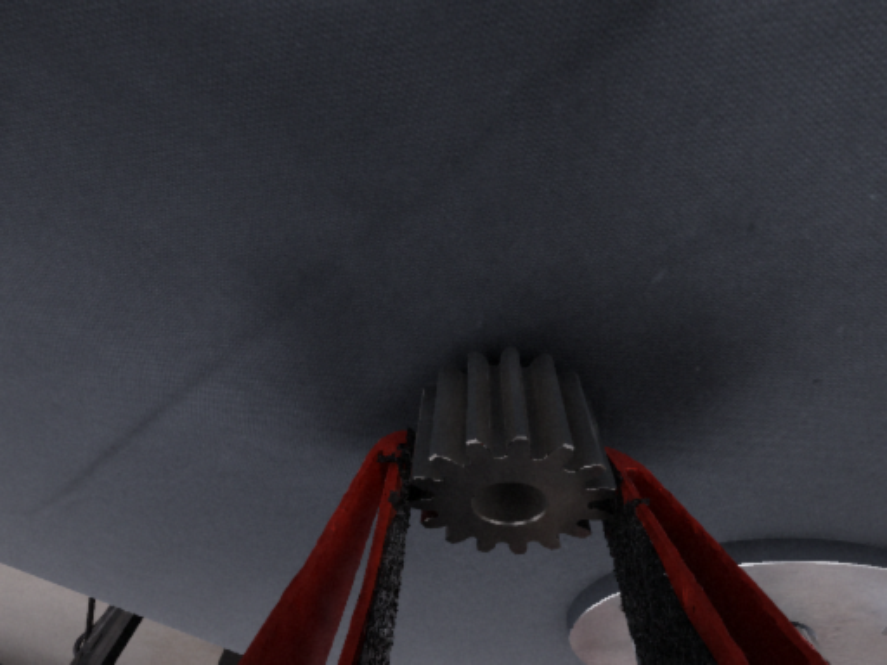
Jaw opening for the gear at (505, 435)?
I'd estimate 3.8 centimetres.
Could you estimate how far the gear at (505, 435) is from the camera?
Approximately 7.7 centimetres.
